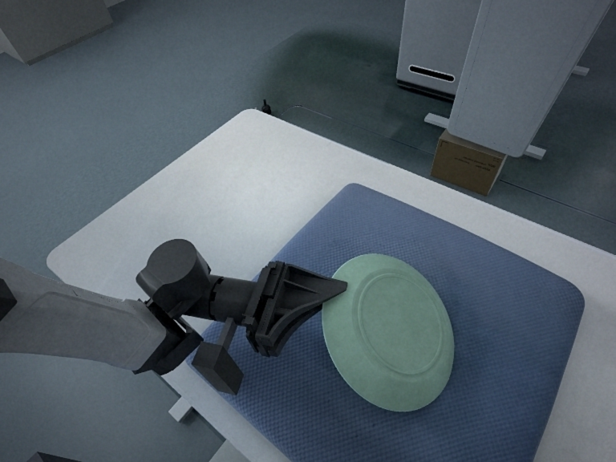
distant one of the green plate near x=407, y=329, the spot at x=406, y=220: The spot at x=406, y=220
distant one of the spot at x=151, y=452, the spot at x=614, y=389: The spot at x=151, y=452
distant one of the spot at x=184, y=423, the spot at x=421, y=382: The spot at x=184, y=423
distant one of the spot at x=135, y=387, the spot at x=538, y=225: The spot at x=135, y=387
